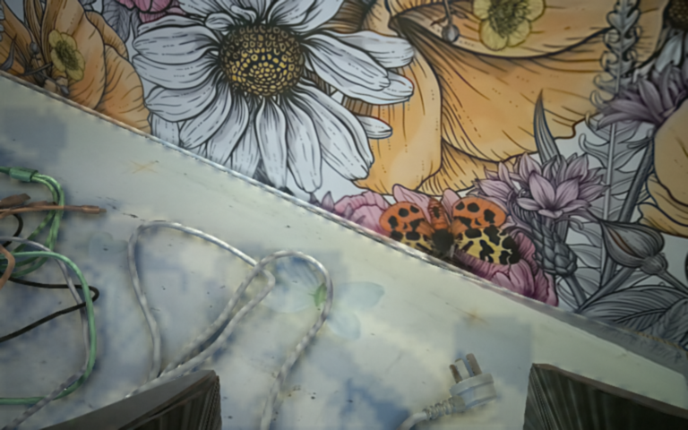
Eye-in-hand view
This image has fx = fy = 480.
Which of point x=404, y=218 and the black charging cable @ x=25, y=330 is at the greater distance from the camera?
point x=404, y=218
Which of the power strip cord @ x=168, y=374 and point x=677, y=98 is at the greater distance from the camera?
point x=677, y=98
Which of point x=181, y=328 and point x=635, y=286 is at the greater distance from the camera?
point x=635, y=286
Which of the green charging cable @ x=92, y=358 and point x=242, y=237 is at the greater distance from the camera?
point x=242, y=237
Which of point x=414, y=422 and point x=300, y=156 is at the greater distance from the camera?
point x=300, y=156
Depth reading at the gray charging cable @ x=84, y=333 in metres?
0.328
